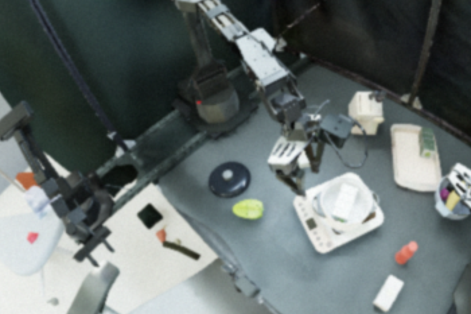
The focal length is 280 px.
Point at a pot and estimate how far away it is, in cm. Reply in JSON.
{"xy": [362, 209], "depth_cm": 59.1}
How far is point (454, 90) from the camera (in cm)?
63.3
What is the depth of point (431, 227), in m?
0.56
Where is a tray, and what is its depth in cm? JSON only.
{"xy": [423, 174], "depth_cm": 64.8}
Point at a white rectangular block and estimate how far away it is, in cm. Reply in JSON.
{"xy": [392, 293], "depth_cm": 48.2}
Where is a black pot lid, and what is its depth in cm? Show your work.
Position in the image: (228, 185)
Opposite edges: (208, 179), (250, 179)
Size in the image = 250 - 208 = 42 px
True size: about 11.2 cm
Depth = focal length * true size / size in the image = 280 * 11.2 / 42 = 74.7 cm
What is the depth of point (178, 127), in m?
0.92
